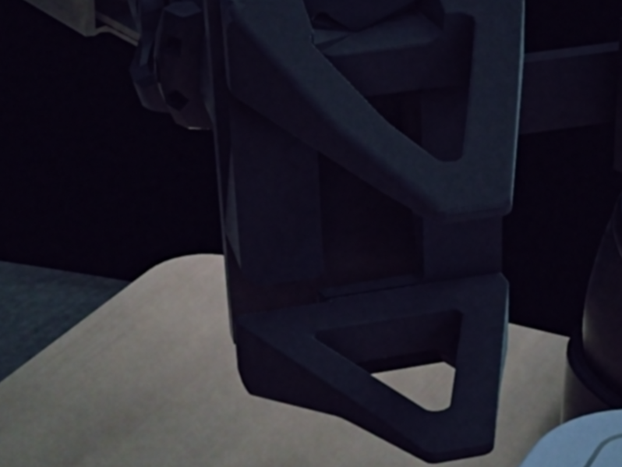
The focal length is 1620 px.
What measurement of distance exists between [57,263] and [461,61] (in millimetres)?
1815

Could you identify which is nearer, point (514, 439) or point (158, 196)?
point (514, 439)

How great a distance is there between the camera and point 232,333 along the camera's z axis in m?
0.416

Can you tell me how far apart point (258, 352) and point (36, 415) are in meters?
0.257

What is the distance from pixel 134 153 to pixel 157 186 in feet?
0.160

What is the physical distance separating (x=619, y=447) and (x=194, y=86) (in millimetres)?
209

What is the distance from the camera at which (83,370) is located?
640 mm

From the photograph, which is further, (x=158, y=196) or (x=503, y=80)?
(x=158, y=196)

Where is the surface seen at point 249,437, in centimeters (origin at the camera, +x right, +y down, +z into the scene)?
(-2.3, 7.5, 59.4)

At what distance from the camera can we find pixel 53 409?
0.616m

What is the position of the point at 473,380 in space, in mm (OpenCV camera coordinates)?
(35, 32, 350)

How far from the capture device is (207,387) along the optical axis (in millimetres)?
626

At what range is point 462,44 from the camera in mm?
353

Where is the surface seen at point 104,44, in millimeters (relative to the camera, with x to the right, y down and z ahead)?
(-248, -226, 1938)

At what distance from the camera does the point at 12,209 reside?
2124 mm

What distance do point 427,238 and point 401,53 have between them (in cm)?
5.7

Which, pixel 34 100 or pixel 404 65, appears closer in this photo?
pixel 404 65

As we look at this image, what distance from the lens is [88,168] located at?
204.6 centimetres

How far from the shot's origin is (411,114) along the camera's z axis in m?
0.384

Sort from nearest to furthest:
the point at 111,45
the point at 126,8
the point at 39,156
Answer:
the point at 126,8, the point at 111,45, the point at 39,156

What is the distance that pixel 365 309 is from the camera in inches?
15.15

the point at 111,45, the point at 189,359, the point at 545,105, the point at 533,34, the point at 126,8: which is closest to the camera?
the point at 545,105

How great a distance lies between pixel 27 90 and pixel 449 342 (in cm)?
172.0
